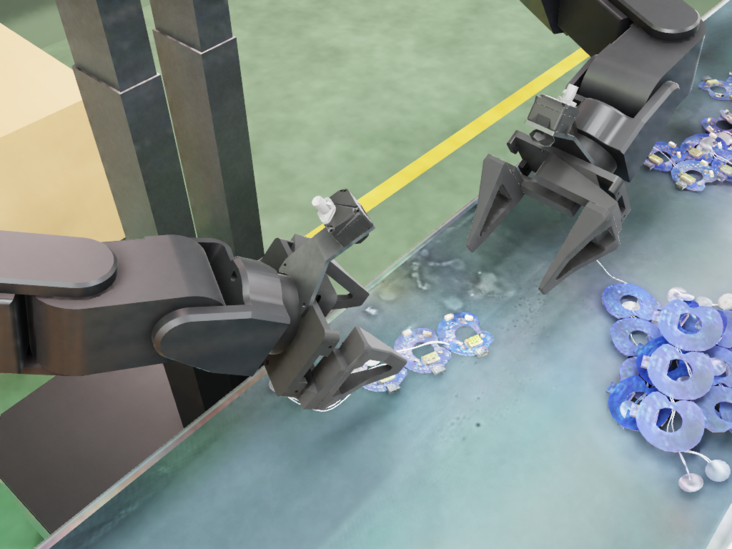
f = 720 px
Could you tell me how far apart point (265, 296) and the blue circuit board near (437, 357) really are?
207 millimeters.
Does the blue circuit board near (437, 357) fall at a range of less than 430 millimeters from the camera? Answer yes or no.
No.
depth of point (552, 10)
717 millimeters.
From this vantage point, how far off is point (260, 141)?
2118 millimeters.
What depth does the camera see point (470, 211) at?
762 millimeters.
